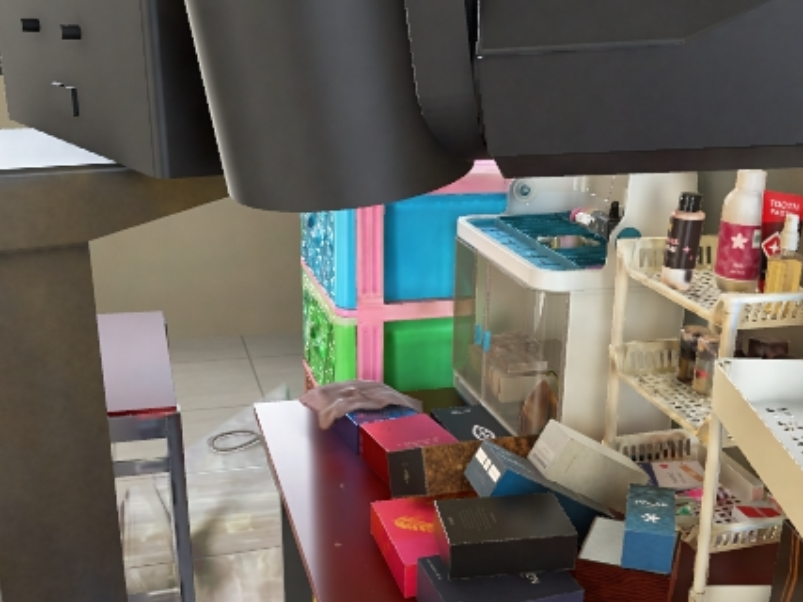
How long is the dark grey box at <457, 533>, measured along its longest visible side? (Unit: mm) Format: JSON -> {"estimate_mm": 160}
